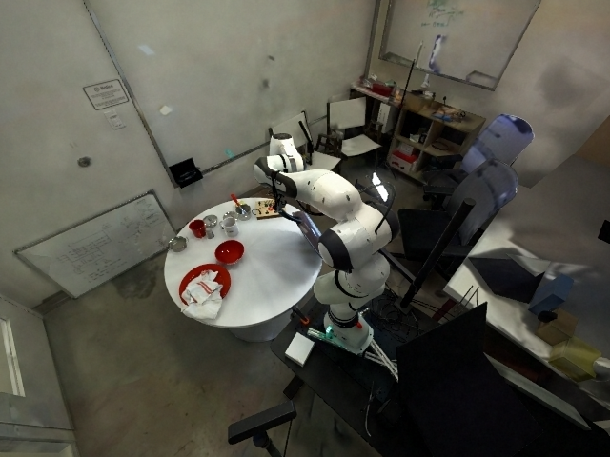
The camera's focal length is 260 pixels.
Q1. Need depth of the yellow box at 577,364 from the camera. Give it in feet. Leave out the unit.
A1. 3.4

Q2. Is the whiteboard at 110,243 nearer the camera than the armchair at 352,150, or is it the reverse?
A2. whiteboard

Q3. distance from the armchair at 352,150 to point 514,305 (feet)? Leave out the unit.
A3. 6.8

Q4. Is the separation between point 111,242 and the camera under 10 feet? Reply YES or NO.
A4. YES

